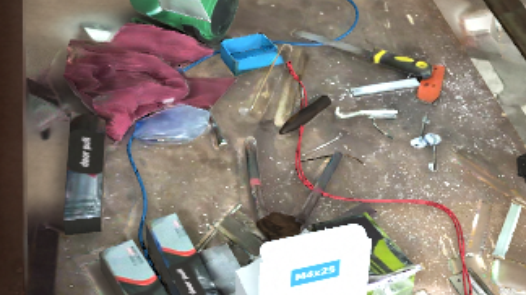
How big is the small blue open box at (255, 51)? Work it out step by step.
Actual span: about 9.0 cm
Endpoints: (222, 60), (275, 46)
Apparent span = sqrt((275 - 222)^2 + (60 - 46)^2) = 55 px
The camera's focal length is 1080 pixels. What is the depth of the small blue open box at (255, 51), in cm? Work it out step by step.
Depth = focal length * actual span / apparent span = 1080 * 9.0 / 55 = 176.7 cm
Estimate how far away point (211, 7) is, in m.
1.740
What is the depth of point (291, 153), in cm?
154.5
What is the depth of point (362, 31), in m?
1.840
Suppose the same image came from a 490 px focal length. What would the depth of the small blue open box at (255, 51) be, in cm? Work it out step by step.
Depth = focal length * actual span / apparent span = 490 * 9.0 / 55 = 80.2 cm
